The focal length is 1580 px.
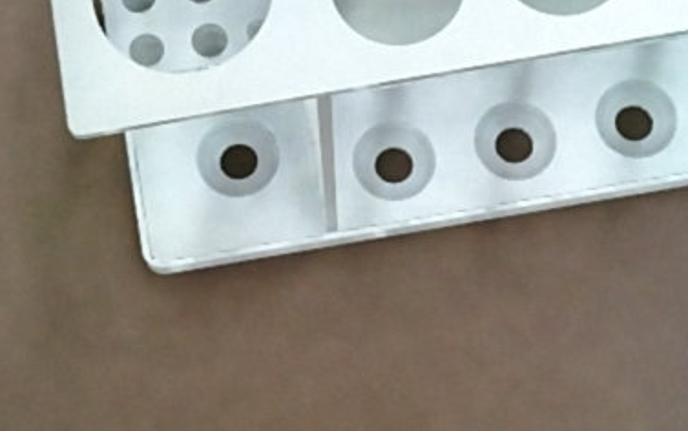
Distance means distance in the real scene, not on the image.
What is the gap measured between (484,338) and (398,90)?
6.1 centimetres

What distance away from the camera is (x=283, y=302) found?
35.7 centimetres

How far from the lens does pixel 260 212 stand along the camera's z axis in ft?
1.174

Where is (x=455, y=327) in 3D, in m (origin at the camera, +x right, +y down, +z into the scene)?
(0.025, 0.025, 0.355)

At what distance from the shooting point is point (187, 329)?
356 mm

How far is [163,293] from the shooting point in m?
0.358

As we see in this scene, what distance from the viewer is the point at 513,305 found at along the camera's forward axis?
0.356 metres

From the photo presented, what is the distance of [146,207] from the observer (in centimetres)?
35.9

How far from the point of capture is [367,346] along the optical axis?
0.354 metres

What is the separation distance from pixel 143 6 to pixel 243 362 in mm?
88

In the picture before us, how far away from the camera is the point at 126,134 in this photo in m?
0.362

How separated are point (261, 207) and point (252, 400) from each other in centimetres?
4.4

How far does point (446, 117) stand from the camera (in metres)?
0.363

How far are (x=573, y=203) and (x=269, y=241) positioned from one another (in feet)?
0.230

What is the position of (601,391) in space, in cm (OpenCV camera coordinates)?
(5.7, 3.9, 35.0)

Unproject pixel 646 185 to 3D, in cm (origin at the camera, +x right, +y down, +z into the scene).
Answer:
(6.8, -0.7, 35.7)

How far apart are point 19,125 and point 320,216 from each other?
2.93 inches
